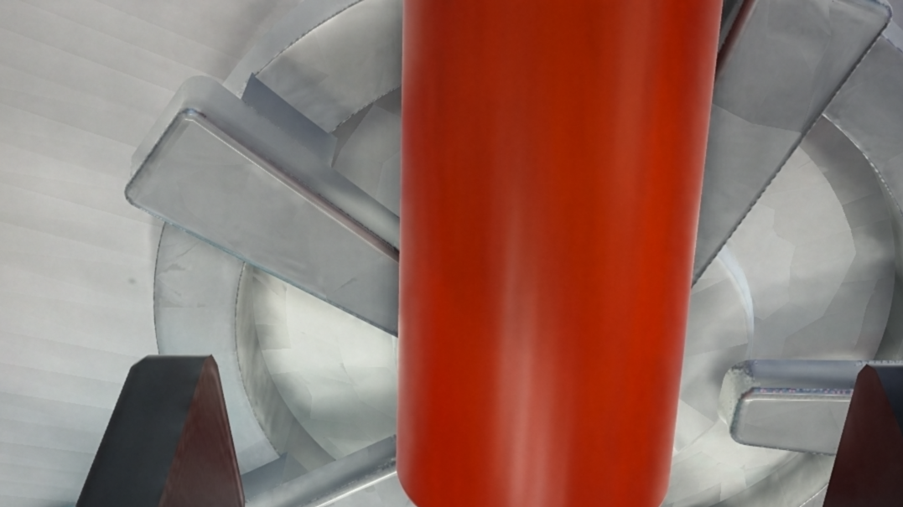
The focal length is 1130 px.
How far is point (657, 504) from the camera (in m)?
0.14
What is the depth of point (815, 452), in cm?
17.2
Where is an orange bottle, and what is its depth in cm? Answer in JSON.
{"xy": [582, 132], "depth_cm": 11.3}
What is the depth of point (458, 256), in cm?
12.2
